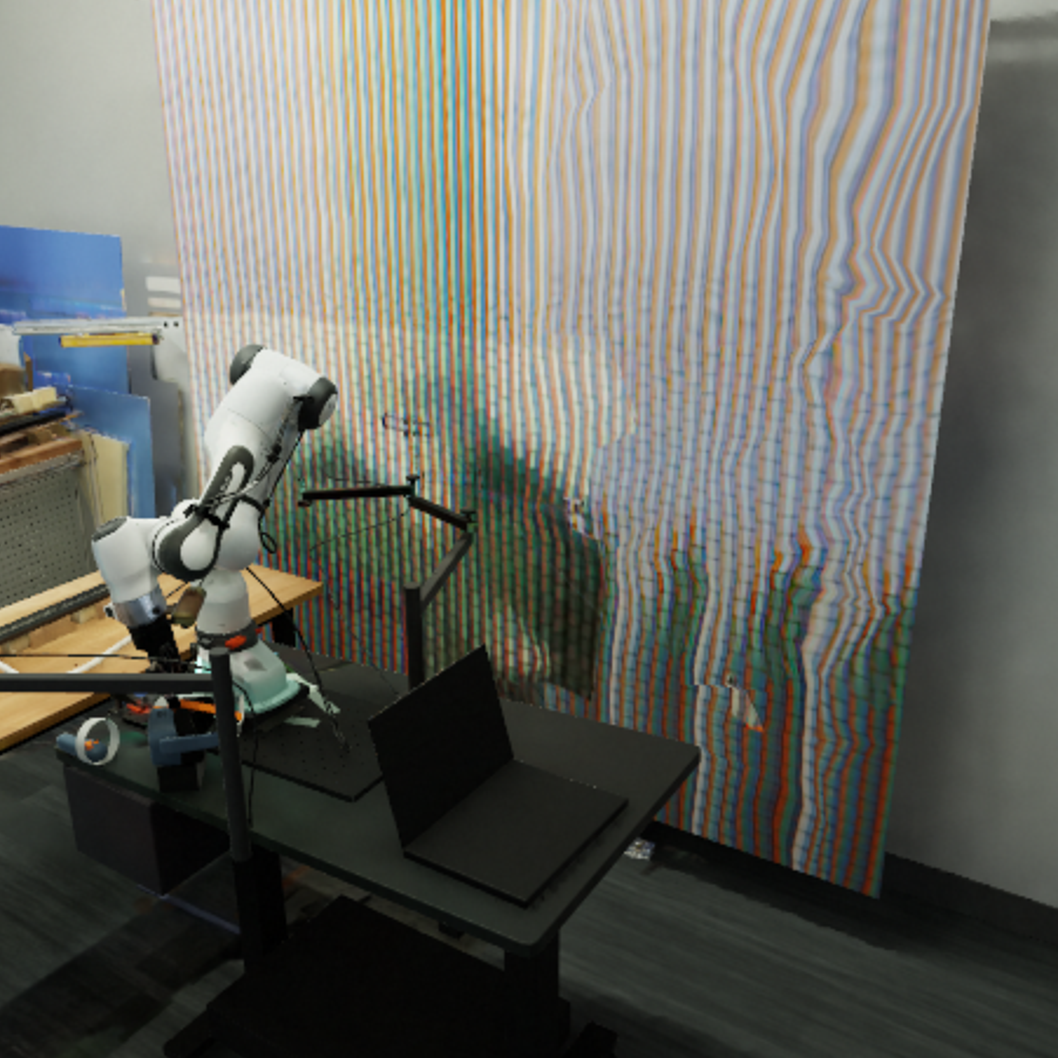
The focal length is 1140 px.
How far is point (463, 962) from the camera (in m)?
2.457
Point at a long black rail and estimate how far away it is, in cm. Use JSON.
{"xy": [3, 639], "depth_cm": 265.2}
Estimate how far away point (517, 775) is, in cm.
207.5
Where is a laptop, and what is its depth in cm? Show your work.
Location: (521, 850)
Edges: (396, 699), (559, 874)
Size in the image = √((559 - 396)² + (874 - 699)²) = 239 px
Actual size ≈ 38.2 cm
Distance = focal length · actual size / size in the image = 1140 · 38.2 / 239 = 182.2 cm
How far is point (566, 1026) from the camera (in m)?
2.336
